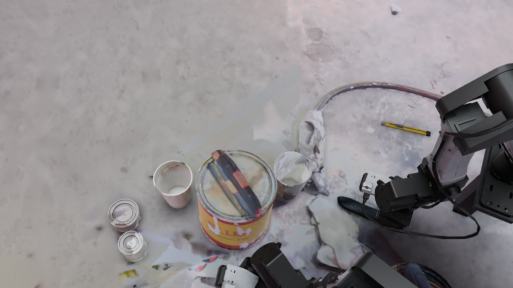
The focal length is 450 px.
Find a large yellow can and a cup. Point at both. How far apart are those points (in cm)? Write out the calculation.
Large yellow can: pixel (220, 238), depth ≈ 102.3 cm
Cup: pixel (172, 183), depth ≈ 112.6 cm
Difference in the image plane ≈ 17.1 cm
Depth difference = 112.6 − 102.3 = 10.3 cm
Distance = √(difference in the image plane² + depth difference²) = √(17.1² + 10.3²) = 20.0 cm
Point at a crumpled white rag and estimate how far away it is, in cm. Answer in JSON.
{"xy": [308, 149], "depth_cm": 117.4}
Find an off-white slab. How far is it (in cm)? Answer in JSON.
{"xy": [333, 238], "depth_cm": 107.3}
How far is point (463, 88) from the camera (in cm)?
67.2
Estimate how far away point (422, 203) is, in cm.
92.6
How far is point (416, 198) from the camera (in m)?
0.902
